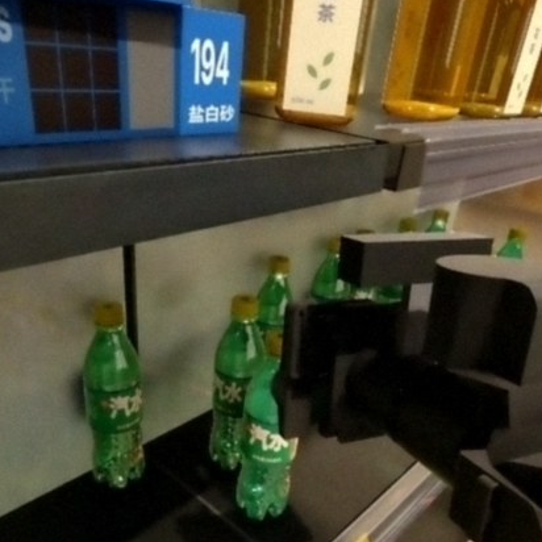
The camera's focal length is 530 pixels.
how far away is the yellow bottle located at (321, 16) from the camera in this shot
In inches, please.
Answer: 14.3
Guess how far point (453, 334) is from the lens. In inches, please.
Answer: 9.8
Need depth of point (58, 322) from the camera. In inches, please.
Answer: 21.0
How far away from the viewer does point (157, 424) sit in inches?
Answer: 26.9
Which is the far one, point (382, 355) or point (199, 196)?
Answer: point (382, 355)
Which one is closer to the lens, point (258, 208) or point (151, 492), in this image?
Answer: point (258, 208)
